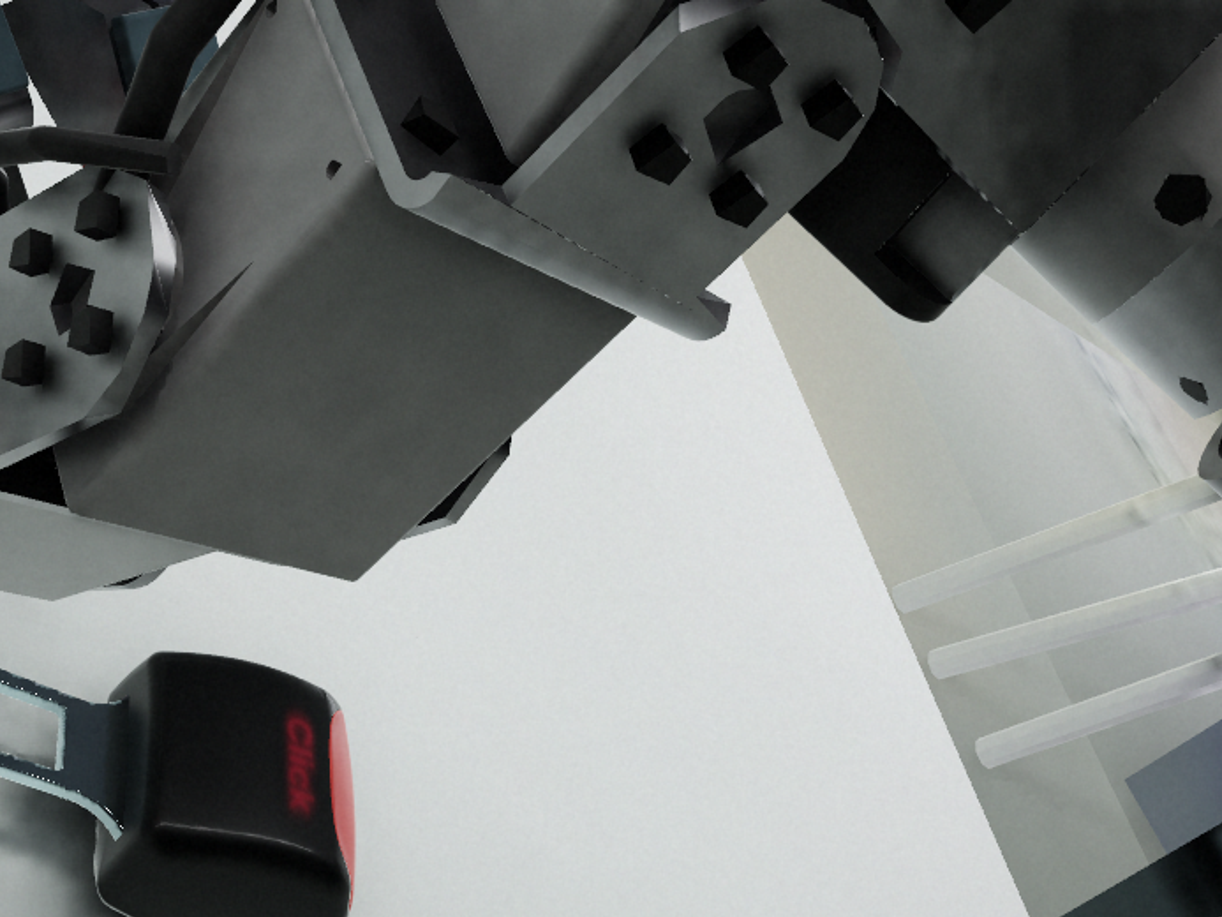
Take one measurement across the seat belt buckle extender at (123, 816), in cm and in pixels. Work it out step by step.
Physical size ≈ 4.8 cm
Edges: (108, 906), (151, 654)
Size in the image = √((151 − 108)² + (906 − 654)²) = 256 px
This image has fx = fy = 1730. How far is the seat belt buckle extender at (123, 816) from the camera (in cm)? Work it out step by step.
Distance from the camera = focal length × physical size / size in the image = 1730 × 4.8 / 256 = 32.4 cm
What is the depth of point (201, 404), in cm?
13.8
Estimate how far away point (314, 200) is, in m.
0.127
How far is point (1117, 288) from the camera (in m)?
0.181
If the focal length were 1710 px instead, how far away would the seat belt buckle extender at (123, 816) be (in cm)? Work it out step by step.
Distance from the camera = focal length × physical size / size in the image = 1710 × 4.8 / 256 = 32.1 cm
